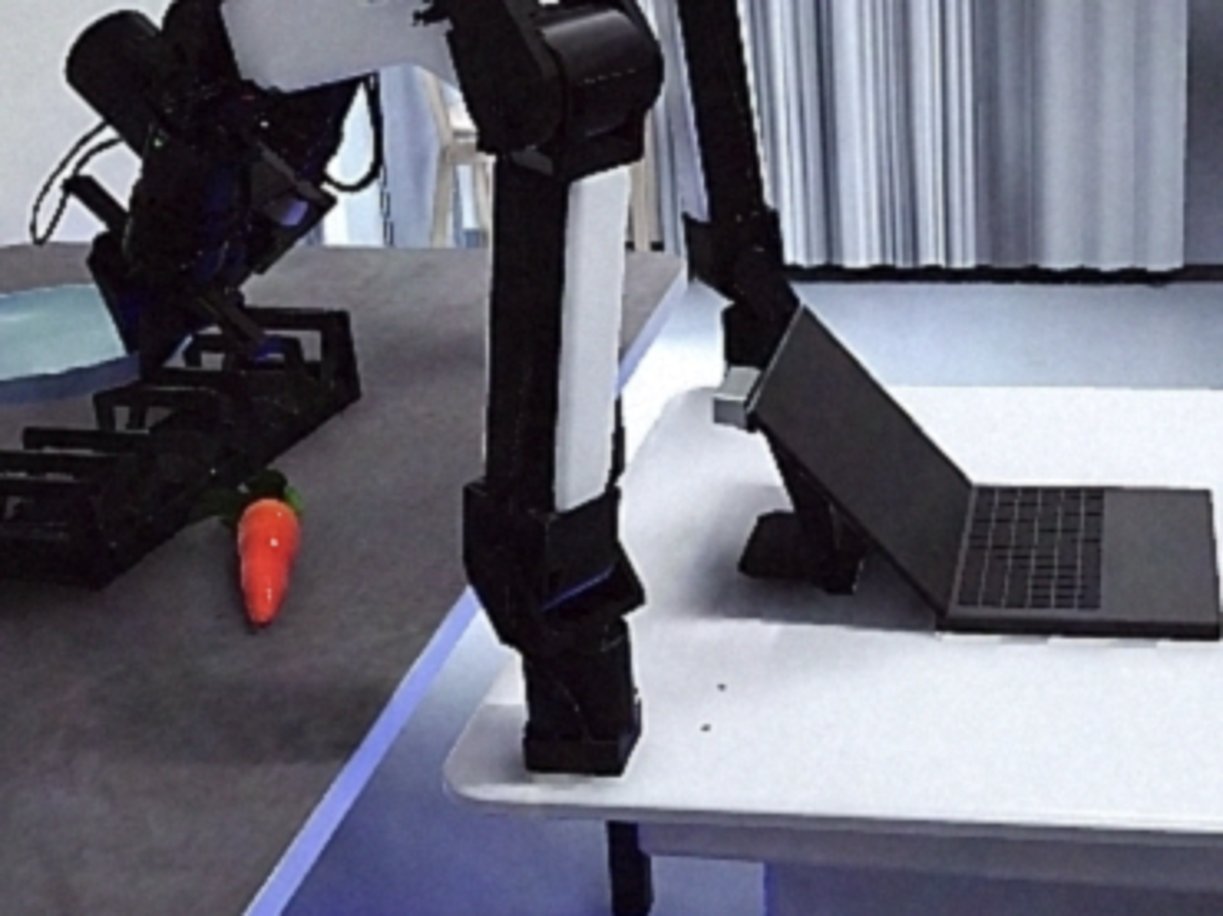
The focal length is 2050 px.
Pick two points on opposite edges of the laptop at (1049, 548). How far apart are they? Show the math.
Actual span ≈ 31.7 cm
Endpoints: (747, 411), (1222, 628)
Span in pixels = √((1222 - 747)² + (628 - 411)²) = 522 px
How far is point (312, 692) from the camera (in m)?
1.23
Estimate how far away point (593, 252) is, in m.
1.01
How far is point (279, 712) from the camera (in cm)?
121.0
